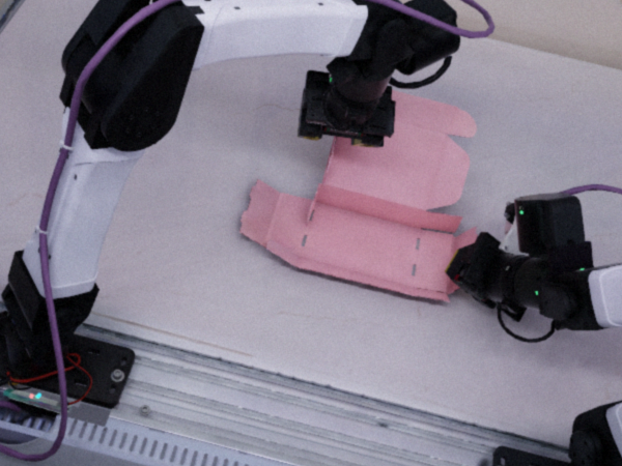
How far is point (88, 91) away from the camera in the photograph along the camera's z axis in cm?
66.3

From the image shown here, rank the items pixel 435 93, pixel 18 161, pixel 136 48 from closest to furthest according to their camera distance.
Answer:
pixel 136 48
pixel 18 161
pixel 435 93

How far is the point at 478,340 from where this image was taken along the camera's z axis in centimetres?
104.3

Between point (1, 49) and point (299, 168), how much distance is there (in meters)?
0.479

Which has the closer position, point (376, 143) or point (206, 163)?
point (376, 143)

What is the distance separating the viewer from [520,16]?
1.400m

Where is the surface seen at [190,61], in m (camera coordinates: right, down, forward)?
(-0.093, -0.132, 0.646)

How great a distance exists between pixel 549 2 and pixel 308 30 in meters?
0.780

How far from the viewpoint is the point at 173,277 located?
1.028 m

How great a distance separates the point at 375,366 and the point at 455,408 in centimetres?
10.2

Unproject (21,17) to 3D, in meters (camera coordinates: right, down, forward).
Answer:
(-0.445, -0.332, 1.278)

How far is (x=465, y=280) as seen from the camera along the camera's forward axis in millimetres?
990

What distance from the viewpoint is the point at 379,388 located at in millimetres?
979

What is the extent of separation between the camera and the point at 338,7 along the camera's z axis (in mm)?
729

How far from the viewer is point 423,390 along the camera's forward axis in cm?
98.7

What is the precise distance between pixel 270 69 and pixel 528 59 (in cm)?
44.0

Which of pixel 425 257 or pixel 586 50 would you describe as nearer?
pixel 425 257
